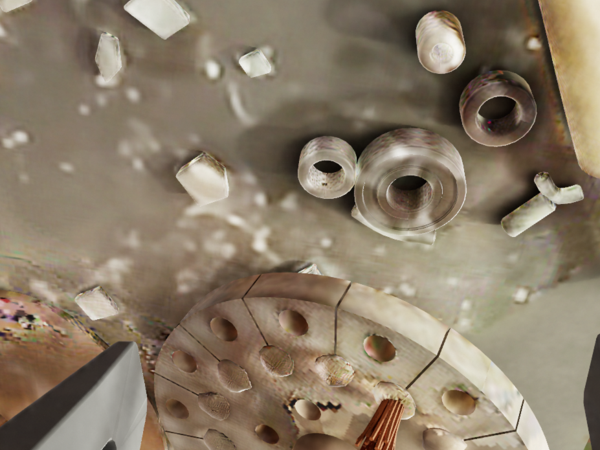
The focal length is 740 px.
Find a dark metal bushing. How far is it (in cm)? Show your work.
Position in the image: (482, 85)
Opposite edges: (462, 121), (532, 95)
Size in the image = √((532 - 462)² + (121 - 95)²) = 75 px
Physical size ≈ 1.8 cm
Distance from the camera = focal length · physical size / size in the image = 740 · 1.8 / 75 = 17.8 cm
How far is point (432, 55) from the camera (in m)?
0.177
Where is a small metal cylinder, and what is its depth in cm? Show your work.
Position in the image: (433, 31)
Opposite edges: (437, 10), (444, 73)
Size in the image = √((444 - 437)² + (73 - 10)²) = 63 px
Physical size ≈ 1.6 cm
Distance from the camera = focal length · physical size / size in the image = 740 · 1.6 / 63 = 18.8 cm
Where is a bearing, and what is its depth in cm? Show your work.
Position in the image: (408, 213)
Opposite edges: (354, 186), (464, 177)
Size in the image = √((464 - 354)² + (186 - 177)²) = 110 px
Physical size ≈ 3.0 cm
Distance from the camera = focal length · physical size / size in the image = 740 · 3.0 / 110 = 20.2 cm
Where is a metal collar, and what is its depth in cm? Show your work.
Position in the image: (344, 158)
Opposite edges: (327, 136), (327, 198)
Size in the image = 198 - 136 = 62 px
Physical size ≈ 1.7 cm
Distance from the camera = focal length · physical size / size in the image = 740 · 1.7 / 62 = 20.3 cm
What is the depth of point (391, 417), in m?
0.202
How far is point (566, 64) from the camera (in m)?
0.166
